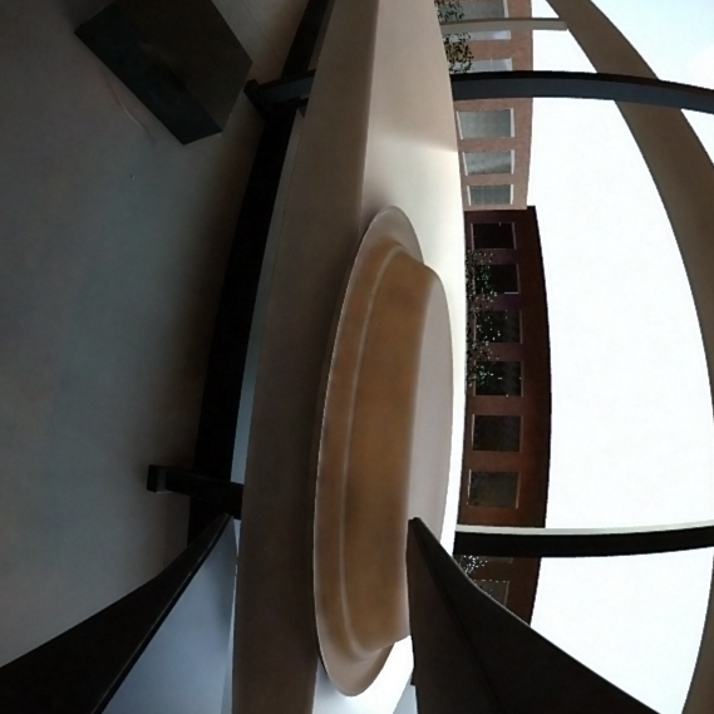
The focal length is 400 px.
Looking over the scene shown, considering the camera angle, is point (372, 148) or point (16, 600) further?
point (16, 600)

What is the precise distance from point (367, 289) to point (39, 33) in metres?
1.025

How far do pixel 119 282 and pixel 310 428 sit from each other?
919 millimetres

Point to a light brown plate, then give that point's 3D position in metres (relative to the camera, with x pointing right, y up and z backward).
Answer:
[388, 350], at (0.009, 0.002, -0.115)

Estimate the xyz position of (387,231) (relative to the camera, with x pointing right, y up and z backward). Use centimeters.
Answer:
(1.3, 5.2, -16.2)

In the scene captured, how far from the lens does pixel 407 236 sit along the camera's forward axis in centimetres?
20.2

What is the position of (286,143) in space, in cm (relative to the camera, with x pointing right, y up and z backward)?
(-25.6, 79.7, -133.3)

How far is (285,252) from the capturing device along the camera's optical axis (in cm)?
13.6

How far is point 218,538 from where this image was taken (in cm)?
7.3

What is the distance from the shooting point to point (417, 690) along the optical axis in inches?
2.49

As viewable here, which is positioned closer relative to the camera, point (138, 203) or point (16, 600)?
point (16, 600)

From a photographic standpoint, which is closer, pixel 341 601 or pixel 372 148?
pixel 341 601

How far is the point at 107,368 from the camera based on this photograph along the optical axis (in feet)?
2.613

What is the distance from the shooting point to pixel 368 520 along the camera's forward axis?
3.98 inches

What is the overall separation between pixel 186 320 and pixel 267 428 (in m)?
1.058

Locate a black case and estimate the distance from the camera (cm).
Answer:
[175,26], 68.7 cm

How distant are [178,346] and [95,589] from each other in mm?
685

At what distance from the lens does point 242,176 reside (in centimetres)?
130.0

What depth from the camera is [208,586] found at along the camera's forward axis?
65 millimetres
